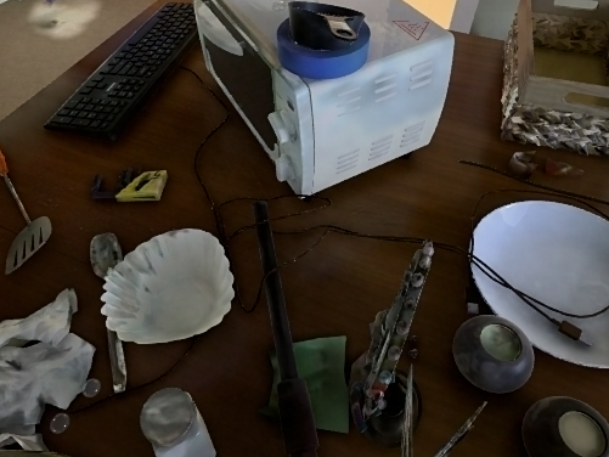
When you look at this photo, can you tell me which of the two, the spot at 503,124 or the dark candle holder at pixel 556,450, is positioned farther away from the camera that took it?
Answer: the spot at 503,124
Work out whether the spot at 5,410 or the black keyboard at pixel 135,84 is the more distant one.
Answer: the black keyboard at pixel 135,84
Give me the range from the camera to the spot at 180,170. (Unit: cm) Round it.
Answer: about 70 cm
